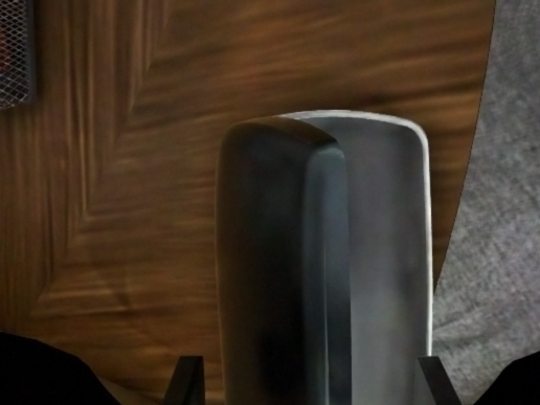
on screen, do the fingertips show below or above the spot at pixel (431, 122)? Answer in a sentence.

In the image, the fingertips are below the spot at pixel (431, 122).

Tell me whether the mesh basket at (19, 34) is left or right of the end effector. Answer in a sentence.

With the gripper as reference, the mesh basket at (19, 34) sits to the left.

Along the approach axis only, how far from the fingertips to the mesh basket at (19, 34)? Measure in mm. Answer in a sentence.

The fingertips would come level with the mesh basket at (19, 34) after a forward move of 82 mm.

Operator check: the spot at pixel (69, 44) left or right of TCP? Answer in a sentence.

For alignment with the spot at pixel (69, 44), the direction of travel is left.

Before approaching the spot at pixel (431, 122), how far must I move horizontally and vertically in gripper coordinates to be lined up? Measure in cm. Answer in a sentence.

The sideways and vertical offset from the gripper's axis to the spot at pixel (431, 122) is 4 cm to the right and 8 cm up.

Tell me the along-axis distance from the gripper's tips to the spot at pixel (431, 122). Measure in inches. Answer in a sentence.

The approach-axis offset between the TCP and the spot at pixel (431, 122) is 1 in.

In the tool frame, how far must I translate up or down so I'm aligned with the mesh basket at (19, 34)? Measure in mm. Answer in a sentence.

The up/down move of the end effector in its own frame that lines it up with the mesh basket at (19, 34) is 107 mm up.

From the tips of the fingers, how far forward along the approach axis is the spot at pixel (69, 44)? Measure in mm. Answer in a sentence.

In the pointing direction, the distance still to close between the jaws and the spot at pixel (69, 44) is 76 mm.

